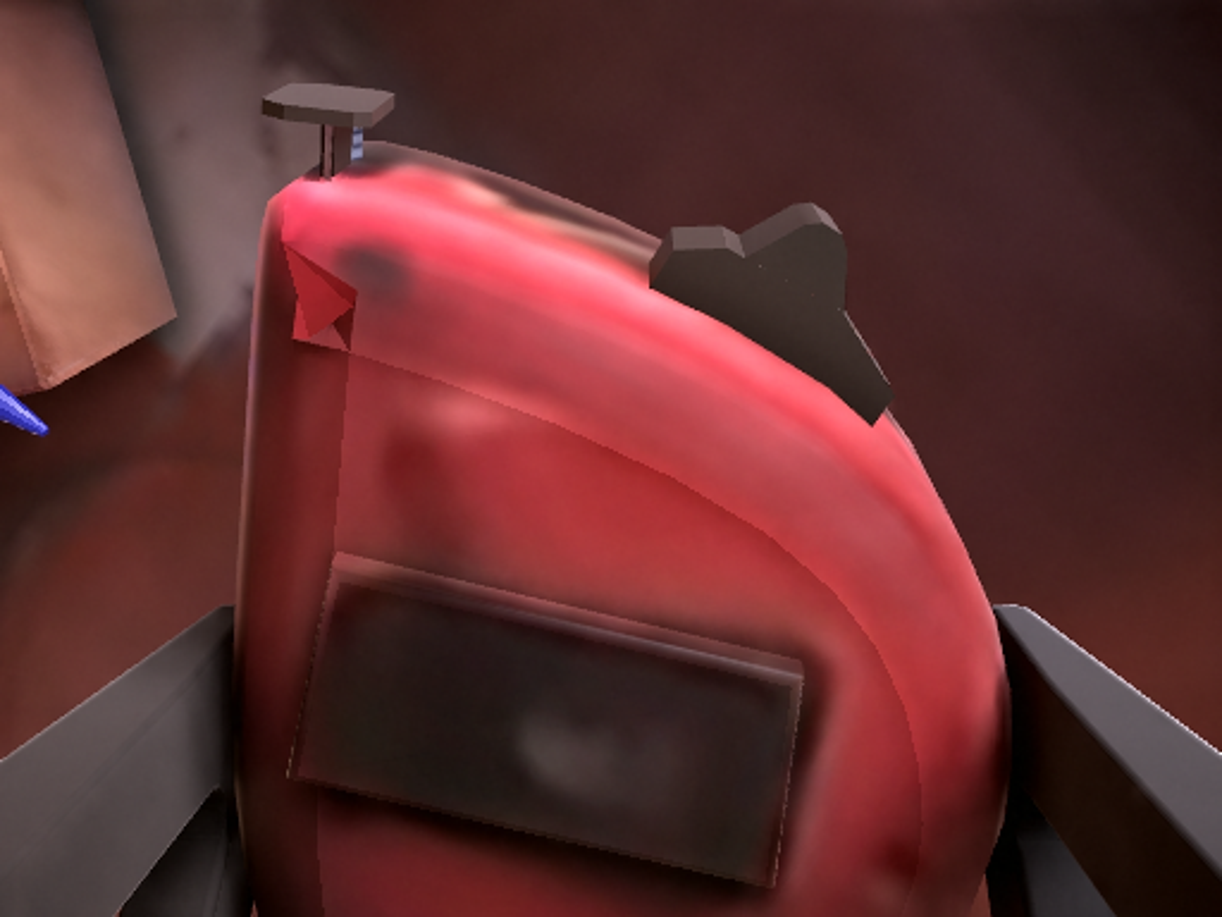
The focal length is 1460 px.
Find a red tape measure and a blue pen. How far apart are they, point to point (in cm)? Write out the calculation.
Red tape measure: at (705, 686), depth: about 9.4 cm
Blue pen: at (13, 404), depth: about 20.6 cm
Difference in the image plane: about 9.3 cm
Depth difference = 20.6 - 9.4 = 11.2 cm
Straight-line distance = sqrt(difference in the image plane^2 + depth difference^2) = sqrt(9.3^2 + 11.2^2) = 14.6 cm
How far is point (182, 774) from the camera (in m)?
0.097
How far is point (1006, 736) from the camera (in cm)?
10.4
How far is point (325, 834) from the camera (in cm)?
10.1
